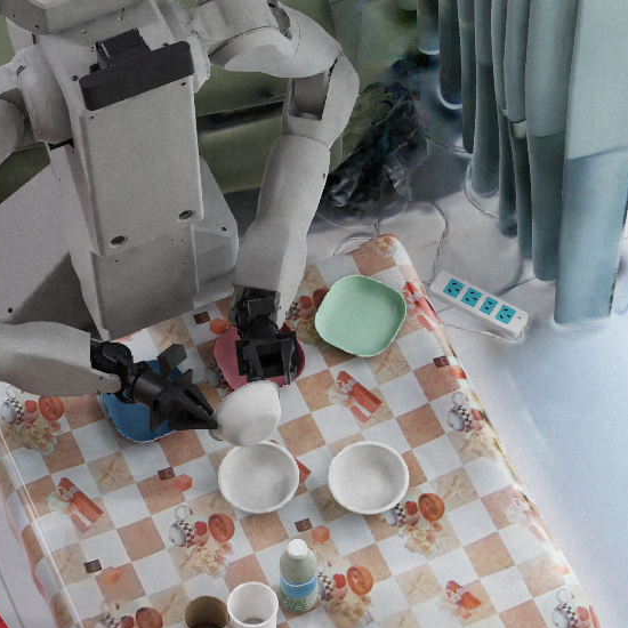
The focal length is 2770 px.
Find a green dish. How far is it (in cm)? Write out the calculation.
Position in the image: (371, 315)
Edges: (324, 297), (396, 333)
Size in pixels = √((396 - 324)² + (333 - 297)²) = 80 px
True size ≈ 13.9 cm
Distance = focal length · true size / size in pixels = 2770 · 13.9 / 80 = 481.3 cm
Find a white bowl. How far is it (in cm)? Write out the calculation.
Position in the image: (354, 476)
Edges: (327, 477), (408, 477)
Size in pixels = 408 - 327 = 81 px
True size ≈ 13.5 cm
Distance = focal length · true size / size in pixels = 2770 · 13.5 / 81 = 461.7 cm
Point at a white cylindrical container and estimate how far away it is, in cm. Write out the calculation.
Position in the image: (248, 619)
Edges: (230, 619), (276, 619)
Size in pixels = 276 - 230 = 46 px
True size ≈ 7.4 cm
Distance = focal length · true size / size in pixels = 2770 · 7.4 / 46 = 445.6 cm
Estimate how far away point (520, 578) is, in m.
4.557
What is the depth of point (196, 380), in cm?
473.5
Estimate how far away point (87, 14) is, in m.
4.212
